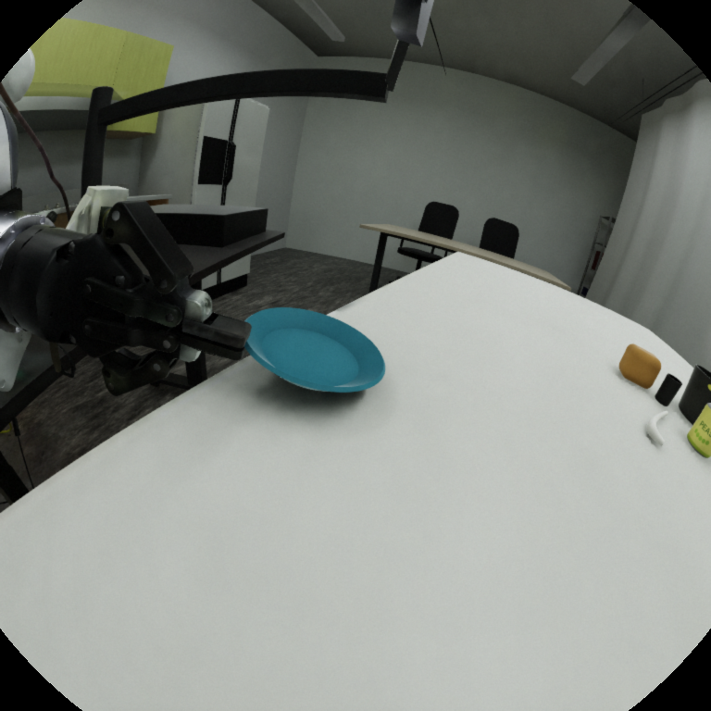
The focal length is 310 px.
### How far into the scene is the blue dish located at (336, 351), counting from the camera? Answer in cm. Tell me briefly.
21.6cm from the camera.

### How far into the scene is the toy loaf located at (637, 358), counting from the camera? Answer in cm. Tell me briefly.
About 29.7cm.

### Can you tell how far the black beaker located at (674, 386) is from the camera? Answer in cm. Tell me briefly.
Around 25.2cm.

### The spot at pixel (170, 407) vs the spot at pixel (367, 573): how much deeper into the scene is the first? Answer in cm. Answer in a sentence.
It's 5.7cm farther away.

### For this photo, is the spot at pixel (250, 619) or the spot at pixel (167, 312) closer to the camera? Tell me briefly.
the spot at pixel (250, 619)

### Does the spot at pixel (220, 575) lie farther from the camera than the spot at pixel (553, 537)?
no

